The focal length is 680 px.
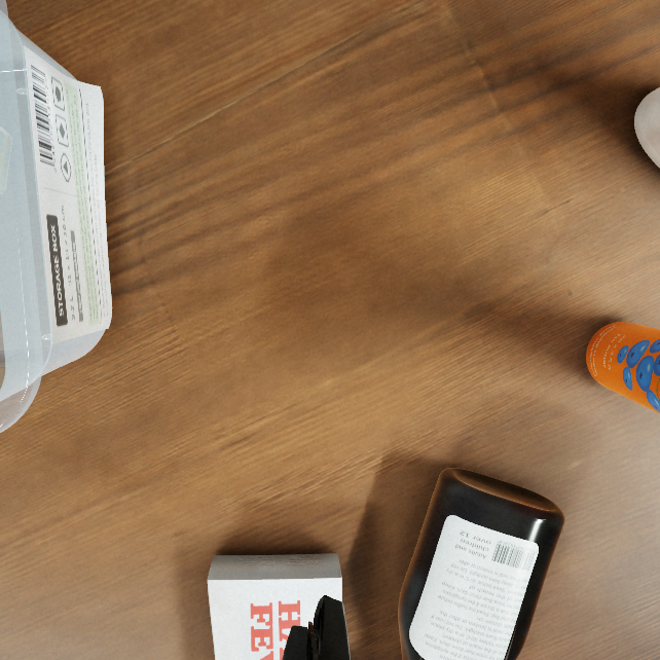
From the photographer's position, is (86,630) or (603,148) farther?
(86,630)

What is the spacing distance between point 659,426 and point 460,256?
0.106 meters

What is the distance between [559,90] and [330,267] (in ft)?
0.369

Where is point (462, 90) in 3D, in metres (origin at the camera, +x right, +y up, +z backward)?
(0.051, 0.093, -0.263)

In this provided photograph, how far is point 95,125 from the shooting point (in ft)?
0.824

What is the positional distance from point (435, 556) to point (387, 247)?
0.388ft

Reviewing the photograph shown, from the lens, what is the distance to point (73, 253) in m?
0.231

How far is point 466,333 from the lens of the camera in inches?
10.72

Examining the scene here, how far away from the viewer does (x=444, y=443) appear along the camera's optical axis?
0.277m

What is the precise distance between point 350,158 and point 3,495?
197 millimetres

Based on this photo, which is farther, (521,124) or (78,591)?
(78,591)

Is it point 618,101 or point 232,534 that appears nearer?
point 618,101

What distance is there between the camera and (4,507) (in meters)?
0.285

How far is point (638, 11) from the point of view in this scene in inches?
10.15

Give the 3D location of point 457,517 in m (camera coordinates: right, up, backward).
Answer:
(0.046, -0.068, -0.248)

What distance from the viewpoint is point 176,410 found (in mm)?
279

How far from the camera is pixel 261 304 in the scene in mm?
273
